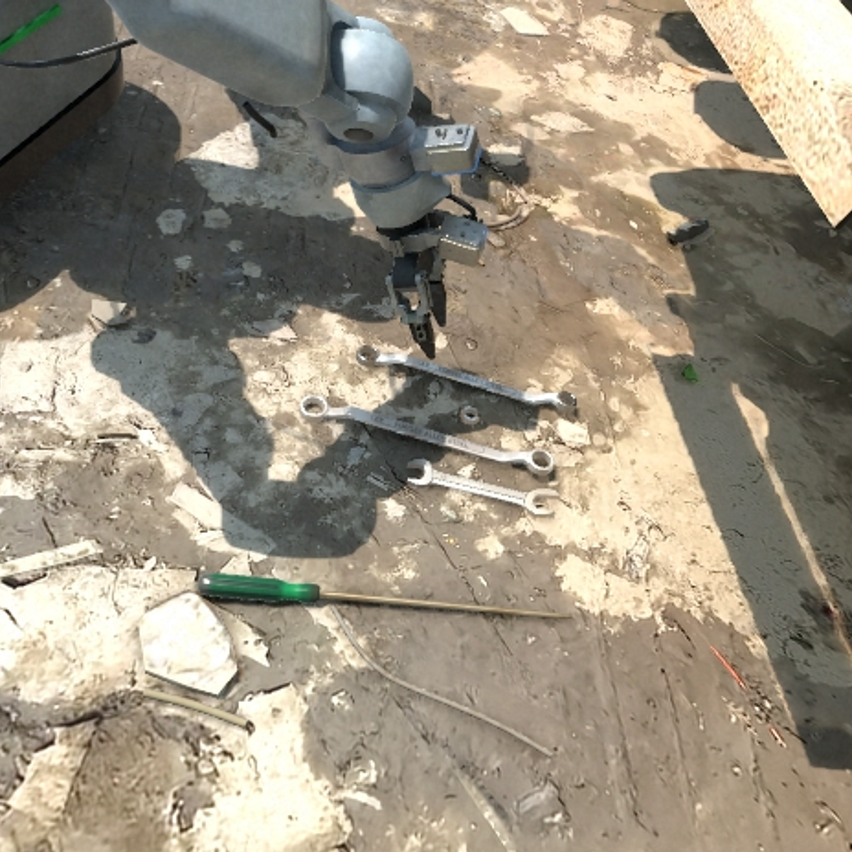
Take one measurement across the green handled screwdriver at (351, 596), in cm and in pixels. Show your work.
True size ≈ 35.8 cm
Edge pixels: (198, 583), (572, 617)
Apparent size = √((572 − 198)² + (617 − 583)²) = 376 px
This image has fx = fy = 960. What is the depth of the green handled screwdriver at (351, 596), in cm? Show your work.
Depth = focal length × true size / apparent size = 960 × 35.8 / 376 = 91.4 cm
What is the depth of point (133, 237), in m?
1.196
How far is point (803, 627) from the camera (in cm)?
102.2
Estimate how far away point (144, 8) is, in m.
0.658
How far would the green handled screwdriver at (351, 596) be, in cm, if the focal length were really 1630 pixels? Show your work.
Depth = focal length × true size / apparent size = 1630 × 35.8 / 376 = 155.2 cm
